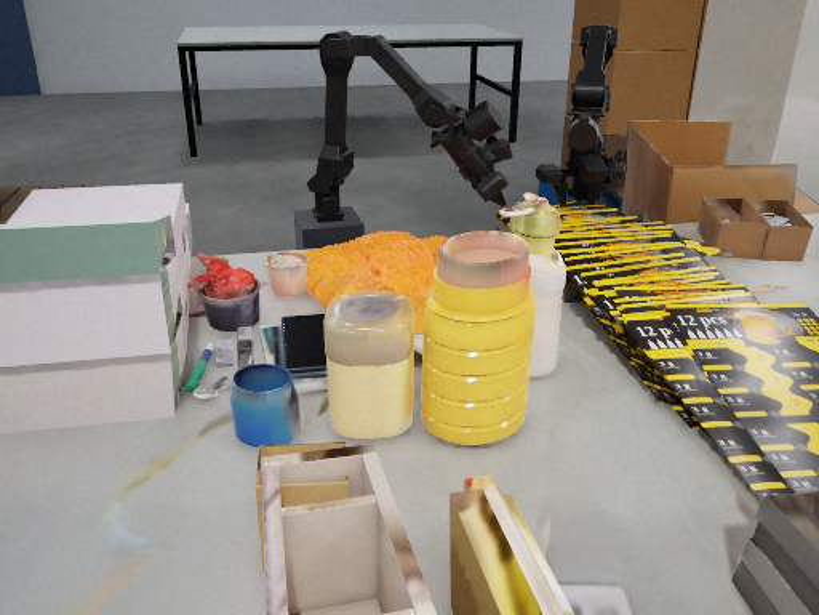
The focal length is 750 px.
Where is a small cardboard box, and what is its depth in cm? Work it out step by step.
Location: (773, 244)
Edge pixels: (697, 227), (812, 232)
Span in the image = √((812 - 697)² + (232 - 227)²) = 115 px
Physical span ≈ 22.9 cm
Distance = focal length · physical span / span in the image = 750 · 22.9 / 115 = 149.3 cm
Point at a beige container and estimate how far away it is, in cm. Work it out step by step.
Location: (376, 369)
Edge pixels: (368, 291), (368, 438)
Span in the image = 438 - 291 = 147 px
Physical span ≈ 18.3 cm
Distance = focal length · physical span / span in the image = 750 · 18.3 / 147 = 93.4 cm
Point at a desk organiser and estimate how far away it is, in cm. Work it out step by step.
Location: (338, 550)
Edge pixels: (264, 533), (404, 529)
Span in the image = √((404 - 264)² + (533 - 529)²) = 140 px
Physical span ≈ 11.5 cm
Distance = focal length · physical span / span in the image = 750 · 11.5 / 140 = 61.6 cm
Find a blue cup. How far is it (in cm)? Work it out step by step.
Location: (267, 396)
Edge pixels: (232, 409), (298, 400)
Span in the image = √((298 - 232)² + (409 - 400)²) = 67 px
Physical span ≈ 8.0 cm
Distance = focal length · physical span / span in the image = 750 · 8.0 / 67 = 89.6 cm
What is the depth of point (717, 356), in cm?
106.1
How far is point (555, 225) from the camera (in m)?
1.00
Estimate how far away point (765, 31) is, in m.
2.22
